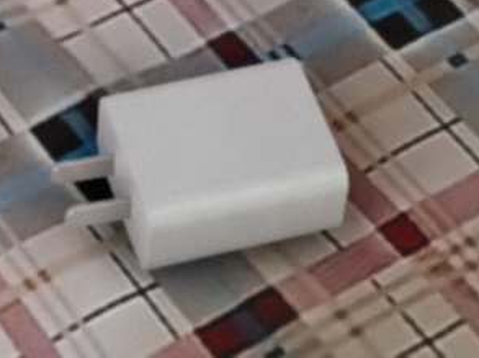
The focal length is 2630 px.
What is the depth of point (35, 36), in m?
0.618
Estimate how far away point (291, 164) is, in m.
0.569
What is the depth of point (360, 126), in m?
0.606
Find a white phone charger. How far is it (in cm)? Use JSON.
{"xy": [185, 149], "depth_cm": 57.0}
